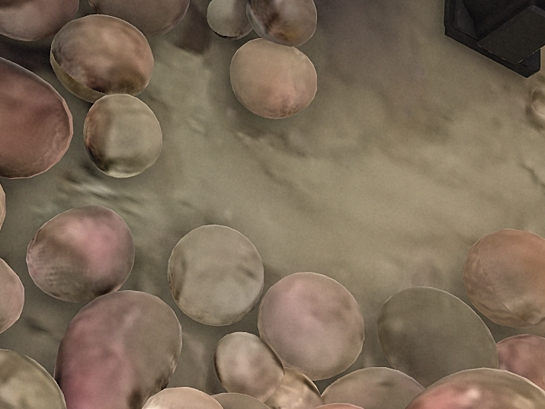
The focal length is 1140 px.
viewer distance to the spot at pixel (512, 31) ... 23.9 inches
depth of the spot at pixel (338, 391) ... 18.2 inches
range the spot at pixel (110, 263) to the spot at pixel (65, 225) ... 0.8 inches
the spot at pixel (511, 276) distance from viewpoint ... 20.8 inches
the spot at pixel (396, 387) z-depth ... 18.2 inches
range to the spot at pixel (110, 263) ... 16.5 inches
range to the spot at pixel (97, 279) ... 16.4 inches
